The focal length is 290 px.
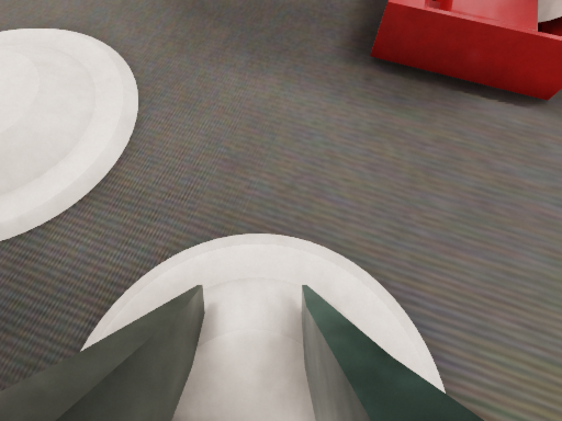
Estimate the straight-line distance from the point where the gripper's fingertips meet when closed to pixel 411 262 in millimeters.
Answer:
59

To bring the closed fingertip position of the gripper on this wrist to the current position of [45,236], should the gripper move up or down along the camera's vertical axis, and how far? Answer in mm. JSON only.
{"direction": "up", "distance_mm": 19}

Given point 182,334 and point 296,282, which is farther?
point 296,282

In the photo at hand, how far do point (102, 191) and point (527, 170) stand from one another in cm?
17.3

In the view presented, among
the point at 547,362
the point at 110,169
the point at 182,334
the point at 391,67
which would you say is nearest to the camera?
the point at 182,334

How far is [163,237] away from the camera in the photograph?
10.7cm

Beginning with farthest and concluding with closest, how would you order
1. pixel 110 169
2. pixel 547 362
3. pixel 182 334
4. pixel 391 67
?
pixel 391 67, pixel 110 169, pixel 547 362, pixel 182 334

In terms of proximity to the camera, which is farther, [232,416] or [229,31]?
[229,31]

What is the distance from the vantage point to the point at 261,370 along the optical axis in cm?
7.8

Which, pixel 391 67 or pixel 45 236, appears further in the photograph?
pixel 391 67

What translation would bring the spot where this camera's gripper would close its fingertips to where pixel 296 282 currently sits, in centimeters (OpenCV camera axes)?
(1.4, -0.4, 1.0)

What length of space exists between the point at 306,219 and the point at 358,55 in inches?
3.66

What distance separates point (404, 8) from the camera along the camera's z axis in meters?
0.120

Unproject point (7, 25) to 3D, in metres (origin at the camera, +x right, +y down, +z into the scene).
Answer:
(-0.143, -0.097, 0.151)

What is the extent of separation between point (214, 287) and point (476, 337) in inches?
3.46

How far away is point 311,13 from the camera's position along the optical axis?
0.513 feet

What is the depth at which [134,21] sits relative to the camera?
0.153 metres

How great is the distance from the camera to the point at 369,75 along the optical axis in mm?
139

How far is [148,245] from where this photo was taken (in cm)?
10.6

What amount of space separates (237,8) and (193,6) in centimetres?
2.4

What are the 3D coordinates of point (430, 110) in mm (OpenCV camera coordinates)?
(68, -46, 131)

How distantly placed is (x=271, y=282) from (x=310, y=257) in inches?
0.63

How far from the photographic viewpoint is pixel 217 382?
0.077m

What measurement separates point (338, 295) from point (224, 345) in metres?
0.039

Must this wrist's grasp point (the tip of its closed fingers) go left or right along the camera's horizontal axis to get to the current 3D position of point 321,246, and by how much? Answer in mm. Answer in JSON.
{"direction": "right", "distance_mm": 23}

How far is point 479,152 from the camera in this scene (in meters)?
0.122

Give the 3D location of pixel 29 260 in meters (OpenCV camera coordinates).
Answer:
(-0.090, 0.018, 0.103)
